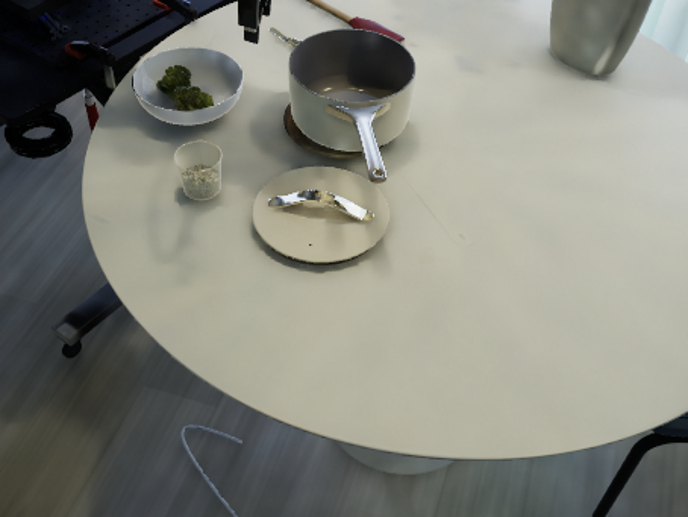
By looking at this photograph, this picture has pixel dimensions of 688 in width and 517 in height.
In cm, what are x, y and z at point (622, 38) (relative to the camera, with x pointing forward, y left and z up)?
(141.1, -48.6, 38.4)

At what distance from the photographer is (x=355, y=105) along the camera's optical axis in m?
1.213

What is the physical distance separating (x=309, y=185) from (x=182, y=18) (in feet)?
1.824

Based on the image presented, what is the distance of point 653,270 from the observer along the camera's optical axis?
116.5 cm

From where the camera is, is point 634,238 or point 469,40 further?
point 469,40

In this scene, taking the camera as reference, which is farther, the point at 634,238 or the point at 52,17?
the point at 52,17

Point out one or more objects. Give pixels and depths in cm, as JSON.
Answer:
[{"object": "white pot", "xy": [326, 99], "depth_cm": 121.5}, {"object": "tall vase", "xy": [617, 5], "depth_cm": 136.4}, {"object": "clear cup", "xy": [205, 188], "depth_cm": 121.5}, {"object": "red spatula", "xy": [382, 29], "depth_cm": 154.0}, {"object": "cream round saucepan lid", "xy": [322, 226], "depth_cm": 117.9}]

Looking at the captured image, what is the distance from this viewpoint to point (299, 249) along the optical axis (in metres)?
1.149

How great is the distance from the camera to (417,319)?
1092 mm

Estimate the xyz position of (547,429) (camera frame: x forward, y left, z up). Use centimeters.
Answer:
(98.1, -25.0, -21.0)

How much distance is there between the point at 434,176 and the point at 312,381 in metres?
0.431

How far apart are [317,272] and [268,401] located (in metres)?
0.220

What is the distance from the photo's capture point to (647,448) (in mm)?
1394

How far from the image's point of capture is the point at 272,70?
146.4 cm

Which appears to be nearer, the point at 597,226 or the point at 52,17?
the point at 597,226

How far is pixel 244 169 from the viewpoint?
1.285 meters

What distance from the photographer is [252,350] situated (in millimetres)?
1049

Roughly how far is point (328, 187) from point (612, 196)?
0.450m
